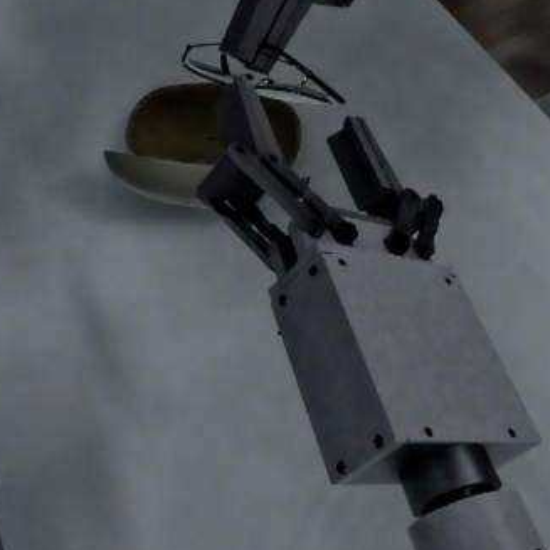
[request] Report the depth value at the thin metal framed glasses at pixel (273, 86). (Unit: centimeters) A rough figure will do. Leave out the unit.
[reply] 43
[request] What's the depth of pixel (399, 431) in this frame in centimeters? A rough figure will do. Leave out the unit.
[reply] 30
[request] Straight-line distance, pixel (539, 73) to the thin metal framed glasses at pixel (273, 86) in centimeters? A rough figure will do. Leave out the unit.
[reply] 145
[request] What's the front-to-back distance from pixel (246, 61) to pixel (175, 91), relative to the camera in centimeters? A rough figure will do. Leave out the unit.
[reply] 27
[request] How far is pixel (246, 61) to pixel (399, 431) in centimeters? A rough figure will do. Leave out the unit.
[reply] 27
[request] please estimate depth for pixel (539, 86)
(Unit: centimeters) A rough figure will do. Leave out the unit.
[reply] 170
